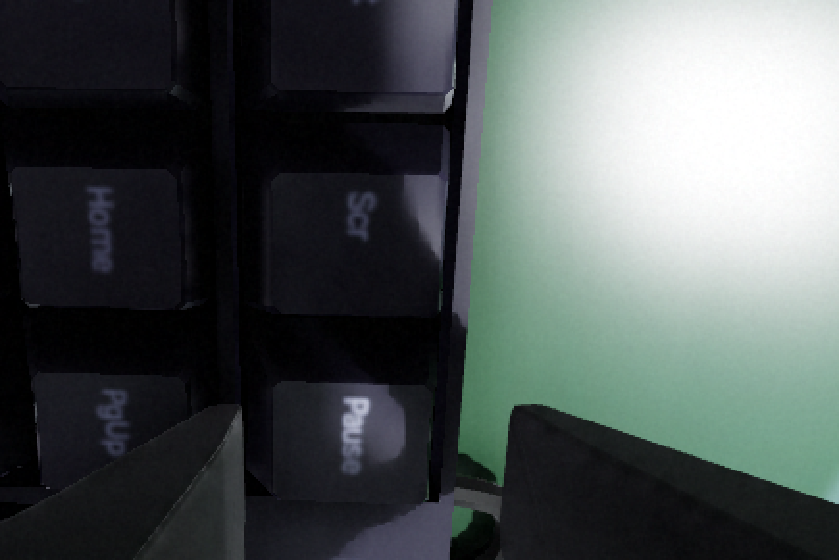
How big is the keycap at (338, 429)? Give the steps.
Physical size ≈ 1.7 cm
Opposite edges: (337, 501), (341, 319)
Size in the image = √((341 − 337)² + (501 − 319)²) = 182 px
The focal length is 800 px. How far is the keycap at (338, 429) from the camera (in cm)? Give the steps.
Depth = focal length × physical size ÷ size in the image = 800 × 1.7 ÷ 182 = 7.5 cm
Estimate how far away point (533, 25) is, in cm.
8.6
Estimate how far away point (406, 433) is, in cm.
7.3
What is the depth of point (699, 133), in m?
0.089
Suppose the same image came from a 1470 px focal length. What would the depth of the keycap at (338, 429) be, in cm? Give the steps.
Depth = focal length × physical size ÷ size in the image = 1470 × 1.7 ÷ 182 = 13.7 cm
